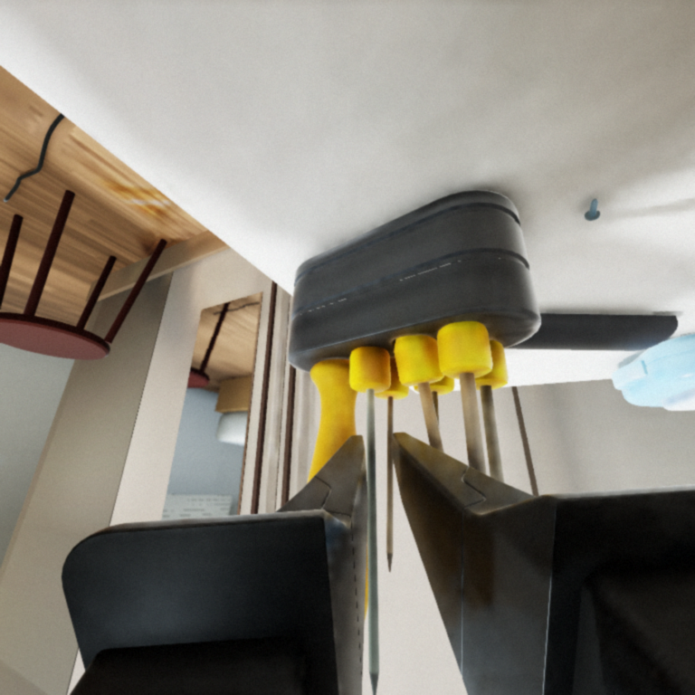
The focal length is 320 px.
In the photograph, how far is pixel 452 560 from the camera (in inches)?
2.40

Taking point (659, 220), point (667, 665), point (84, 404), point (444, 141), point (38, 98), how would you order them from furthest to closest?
point (84, 404) > point (38, 98) > point (659, 220) > point (444, 141) > point (667, 665)

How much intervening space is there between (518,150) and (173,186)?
109mm

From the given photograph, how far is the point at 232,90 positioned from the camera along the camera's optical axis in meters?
0.078

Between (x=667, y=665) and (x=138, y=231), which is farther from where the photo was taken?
(x=138, y=231)

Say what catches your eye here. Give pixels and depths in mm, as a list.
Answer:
- small yellow screwdriver (466, 343): 93 mm
- dark red stool (22, 332): 912 mm
- black screwdriver holder (450, 242): 99 mm
- black elongated bar (637, 329): 183 mm

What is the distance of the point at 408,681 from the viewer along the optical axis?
449 mm

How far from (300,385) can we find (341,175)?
2.135 ft

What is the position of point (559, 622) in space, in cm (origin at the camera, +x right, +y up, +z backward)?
(2.4, -3.2, -3.6)

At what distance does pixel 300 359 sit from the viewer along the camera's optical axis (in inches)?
5.26

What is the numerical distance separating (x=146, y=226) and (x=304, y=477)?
3.530ft

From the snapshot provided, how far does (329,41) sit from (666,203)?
12.2cm

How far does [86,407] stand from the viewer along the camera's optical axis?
3.774 ft

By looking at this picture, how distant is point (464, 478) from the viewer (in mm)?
67

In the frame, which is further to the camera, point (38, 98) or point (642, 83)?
point (38, 98)

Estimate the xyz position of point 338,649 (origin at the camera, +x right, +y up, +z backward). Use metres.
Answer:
(-0.001, -0.037, -0.039)

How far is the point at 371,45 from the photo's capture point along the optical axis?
0.227 feet

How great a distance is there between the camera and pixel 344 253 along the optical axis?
12.6cm
